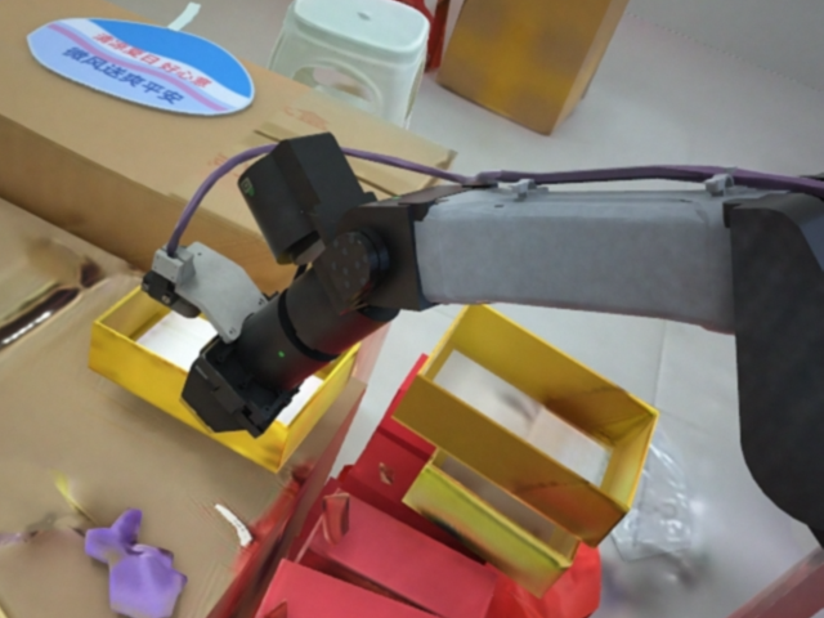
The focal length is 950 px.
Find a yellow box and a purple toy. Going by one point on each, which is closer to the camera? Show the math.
Yellow box: pixel (537, 390), depth ≈ 78.5 cm
Purple toy: pixel (151, 592), depth ≈ 64.0 cm
Comparison: 64.0 < 78.5
Closer to the camera: purple toy
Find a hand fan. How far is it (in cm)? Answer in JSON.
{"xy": [174, 67], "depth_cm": 104.9}
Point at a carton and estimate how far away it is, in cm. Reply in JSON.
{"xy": [540, 45], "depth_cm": 207.2}
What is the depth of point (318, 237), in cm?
58.6
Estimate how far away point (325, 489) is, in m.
0.95
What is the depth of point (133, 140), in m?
0.93
